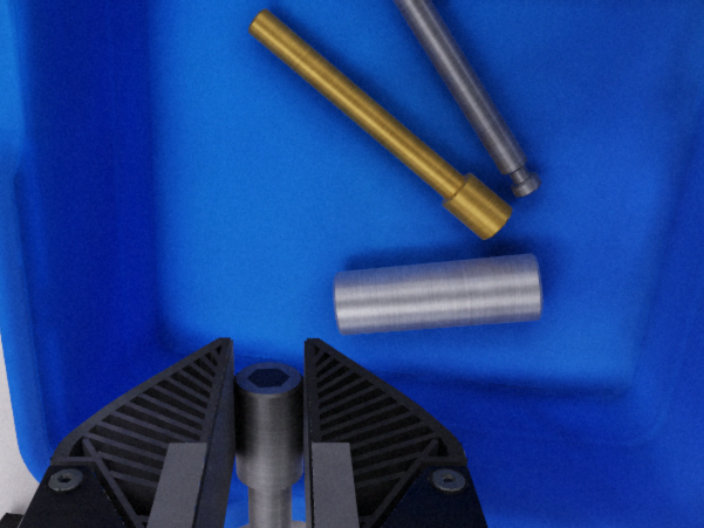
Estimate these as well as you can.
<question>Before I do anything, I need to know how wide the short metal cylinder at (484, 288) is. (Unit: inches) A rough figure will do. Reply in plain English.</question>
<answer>The short metal cylinder at (484, 288) measures 1 inch across.</answer>
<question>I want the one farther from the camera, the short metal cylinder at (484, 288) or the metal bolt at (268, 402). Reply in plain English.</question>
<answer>Between the short metal cylinder at (484, 288) and the metal bolt at (268, 402), the one lying at greater depth is the short metal cylinder.</answer>
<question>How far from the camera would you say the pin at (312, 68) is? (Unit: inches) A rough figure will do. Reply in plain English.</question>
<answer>Looking through the camera, the pin at (312, 68) is about 9 inches away.</answer>
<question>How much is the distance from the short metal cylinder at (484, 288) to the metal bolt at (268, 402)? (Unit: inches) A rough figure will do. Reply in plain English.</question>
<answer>The estimated distance from the metal bolt at (268, 402) to the short metal cylinder at (484, 288) is 5 inches.</answer>
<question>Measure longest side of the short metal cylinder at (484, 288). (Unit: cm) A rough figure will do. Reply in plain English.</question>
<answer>The actual length of the short metal cylinder at (484, 288) is close to 7 centimetres.</answer>
